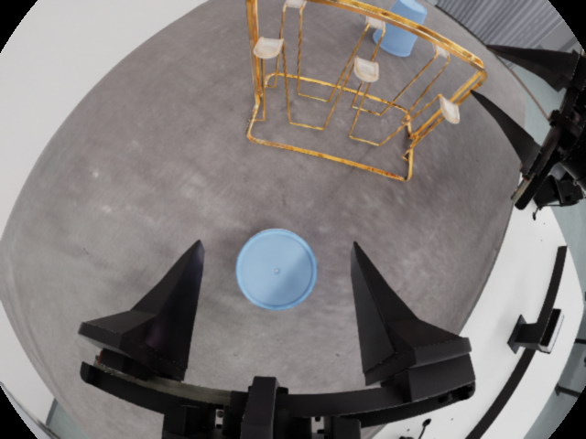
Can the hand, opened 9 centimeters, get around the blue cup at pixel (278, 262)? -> Yes
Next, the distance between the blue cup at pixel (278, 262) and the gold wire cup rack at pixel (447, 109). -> 18.6 centimeters
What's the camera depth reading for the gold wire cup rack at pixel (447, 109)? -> 15.1 centimeters
